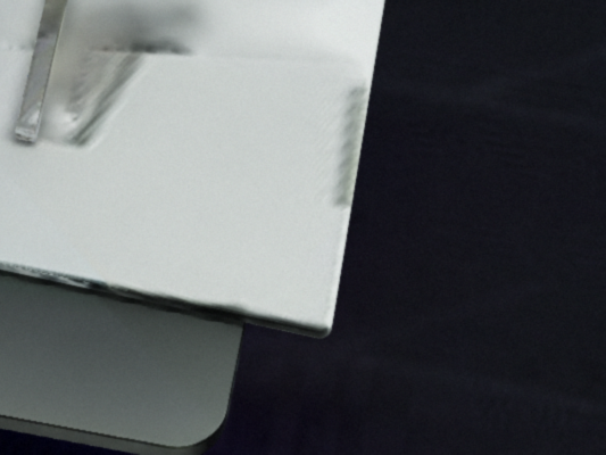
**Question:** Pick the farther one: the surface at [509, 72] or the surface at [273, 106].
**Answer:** The surface at [509, 72]

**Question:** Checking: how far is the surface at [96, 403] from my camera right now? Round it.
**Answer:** 1.0m

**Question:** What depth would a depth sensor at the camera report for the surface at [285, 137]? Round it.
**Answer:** 1.1m

